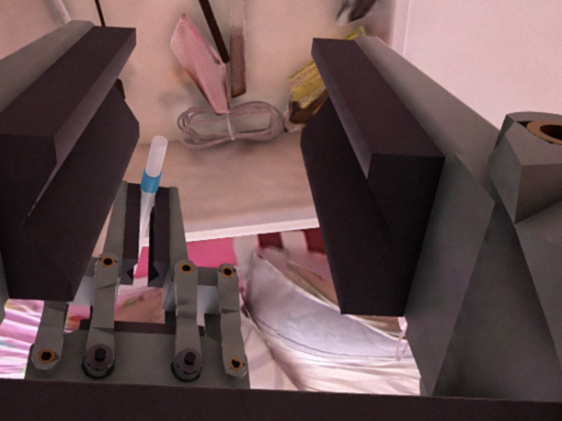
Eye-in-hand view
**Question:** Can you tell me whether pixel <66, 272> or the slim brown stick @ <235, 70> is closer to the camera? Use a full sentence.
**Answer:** Looking at pixel <66, 272> and the slim brown stick @ <235, 70>, the camera sits closer to pixel <66, 272>.

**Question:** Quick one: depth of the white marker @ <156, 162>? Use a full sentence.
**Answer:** From the viewpoint of this photo, the white marker @ <156, 162> is 0.257 metres away.

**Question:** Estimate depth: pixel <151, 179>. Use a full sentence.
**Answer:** Pixel <151, 179> lies at roughly 0.265 metres from the camera.

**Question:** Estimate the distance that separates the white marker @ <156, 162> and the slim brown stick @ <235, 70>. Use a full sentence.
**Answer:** The distance from the white marker @ <156, 162> to the slim brown stick @ <235, 70> is 0.141 metres.

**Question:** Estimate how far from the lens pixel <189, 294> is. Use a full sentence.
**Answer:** Along the camera's viewing axis, pixel <189, 294> is 0.237 metres out.

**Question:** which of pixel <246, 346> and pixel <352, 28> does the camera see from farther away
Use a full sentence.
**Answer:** Measured from the camera, the farther of pixel <246, 346> and pixel <352, 28> is pixel <246, 346>.

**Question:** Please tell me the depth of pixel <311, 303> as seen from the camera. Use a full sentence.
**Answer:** Pixel <311, 303> has a depth from the camera of 0.782 metres.

